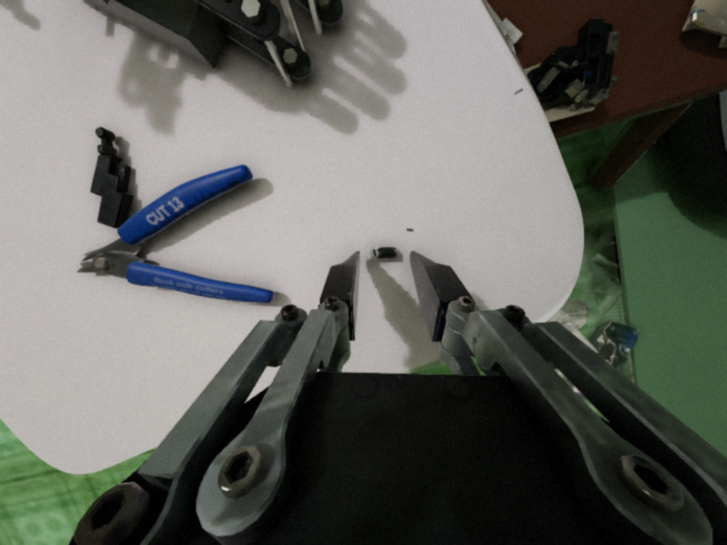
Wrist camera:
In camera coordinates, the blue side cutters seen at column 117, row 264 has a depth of 14.0 cm.
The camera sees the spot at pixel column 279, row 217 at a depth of 14.0 cm.
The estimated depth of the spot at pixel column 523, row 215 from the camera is 13.6 cm.
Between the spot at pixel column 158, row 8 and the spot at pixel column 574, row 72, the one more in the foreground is the spot at pixel column 158, row 8.
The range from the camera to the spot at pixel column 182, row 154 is 13.7 cm.
